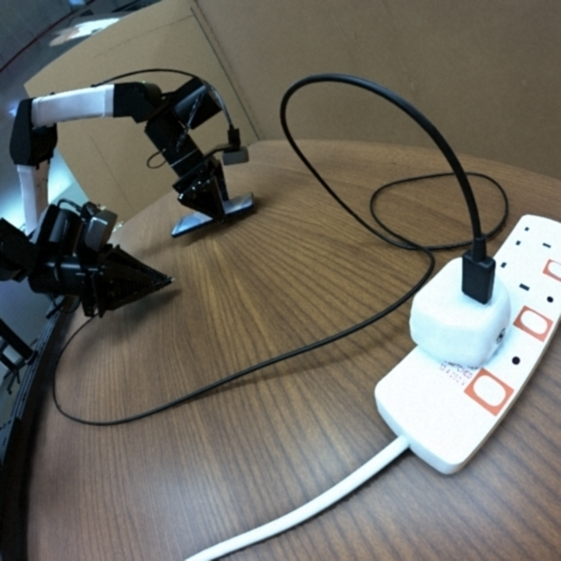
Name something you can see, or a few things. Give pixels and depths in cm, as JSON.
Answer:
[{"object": "black charging cable plug", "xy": [479, 268], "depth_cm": 9.9}, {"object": "white charger plug", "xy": [464, 333], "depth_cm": 10.8}, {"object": "phone", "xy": [189, 223], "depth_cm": 48.6}]

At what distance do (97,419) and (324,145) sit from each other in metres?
0.709

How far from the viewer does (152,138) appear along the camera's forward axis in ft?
1.249

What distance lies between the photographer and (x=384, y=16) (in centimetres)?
27.9

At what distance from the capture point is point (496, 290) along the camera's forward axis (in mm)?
110

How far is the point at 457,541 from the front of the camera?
0.075 meters

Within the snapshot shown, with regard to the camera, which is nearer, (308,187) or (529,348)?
(529,348)

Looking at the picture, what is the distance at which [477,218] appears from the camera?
8.9 cm

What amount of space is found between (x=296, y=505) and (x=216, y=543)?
5.8 cm

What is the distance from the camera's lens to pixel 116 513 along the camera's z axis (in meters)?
0.145

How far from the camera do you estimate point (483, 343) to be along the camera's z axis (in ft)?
0.344

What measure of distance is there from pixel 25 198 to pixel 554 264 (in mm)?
770

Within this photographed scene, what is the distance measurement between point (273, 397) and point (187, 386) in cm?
8.8

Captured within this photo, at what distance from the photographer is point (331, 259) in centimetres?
28.4

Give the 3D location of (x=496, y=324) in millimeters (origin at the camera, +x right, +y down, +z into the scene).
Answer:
(101, 21, 104)

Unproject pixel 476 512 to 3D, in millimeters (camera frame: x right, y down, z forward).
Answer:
(97, 114, 81)

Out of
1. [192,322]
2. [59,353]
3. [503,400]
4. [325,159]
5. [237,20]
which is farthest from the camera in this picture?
[237,20]
